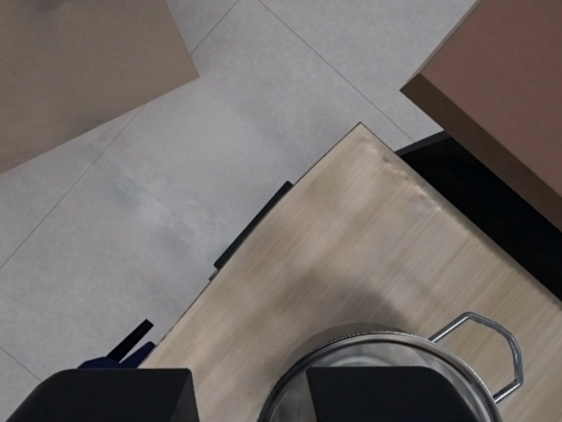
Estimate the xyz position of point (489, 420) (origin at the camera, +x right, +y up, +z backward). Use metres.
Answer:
(0.082, -0.082, -0.130)

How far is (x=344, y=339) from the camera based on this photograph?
0.128 metres

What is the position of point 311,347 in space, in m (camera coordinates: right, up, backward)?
(0.013, -0.059, -0.142)

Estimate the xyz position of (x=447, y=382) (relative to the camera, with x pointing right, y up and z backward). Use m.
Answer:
(0.022, -0.023, -0.044)

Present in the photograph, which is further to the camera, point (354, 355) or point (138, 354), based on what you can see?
point (138, 354)

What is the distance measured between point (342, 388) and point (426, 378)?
0.012 metres

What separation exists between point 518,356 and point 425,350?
3.9 centimetres

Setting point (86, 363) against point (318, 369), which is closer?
point (318, 369)

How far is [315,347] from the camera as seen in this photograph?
141mm

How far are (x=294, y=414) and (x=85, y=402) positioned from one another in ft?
0.468

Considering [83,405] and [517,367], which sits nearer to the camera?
[83,405]

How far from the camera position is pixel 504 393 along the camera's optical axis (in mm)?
135

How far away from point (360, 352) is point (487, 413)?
0.052 meters

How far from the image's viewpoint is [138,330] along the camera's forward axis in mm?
409

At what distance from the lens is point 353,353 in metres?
0.158

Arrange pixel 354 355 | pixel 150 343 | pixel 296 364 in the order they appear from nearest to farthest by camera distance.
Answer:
1. pixel 296 364
2. pixel 354 355
3. pixel 150 343

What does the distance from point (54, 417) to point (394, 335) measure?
11.8 centimetres

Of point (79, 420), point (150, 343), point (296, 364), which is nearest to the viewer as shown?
point (79, 420)

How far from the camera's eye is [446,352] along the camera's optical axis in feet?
0.424

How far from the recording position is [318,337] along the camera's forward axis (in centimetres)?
14.8

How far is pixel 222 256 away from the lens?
1.903 ft

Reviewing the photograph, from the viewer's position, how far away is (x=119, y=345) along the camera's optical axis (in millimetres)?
360

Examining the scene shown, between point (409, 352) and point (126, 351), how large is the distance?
1.041ft
